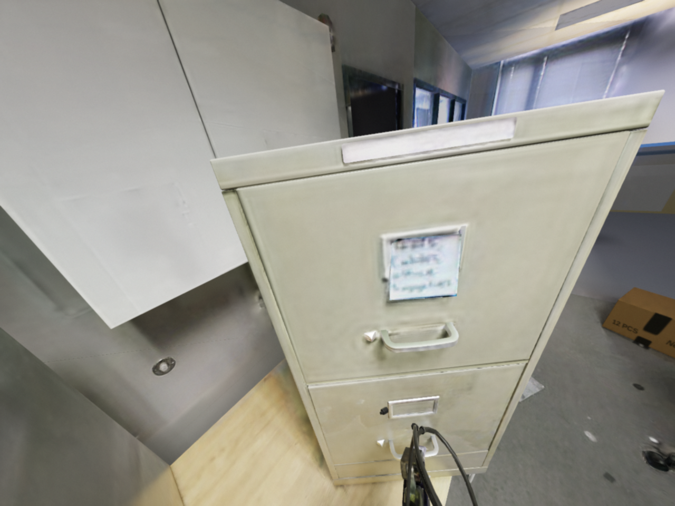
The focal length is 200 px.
closer to camera (the paper note at (424, 258) vs the spot at (318, 360)): The paper note at (424, 258).
est. distance the spot at (406, 459) to the paper note at (424, 258): 0.32 metres.
d(the spot at (562, 206), the spot at (478, 393)): 0.33 metres.
range to the spot at (296, 168): 0.18 metres.
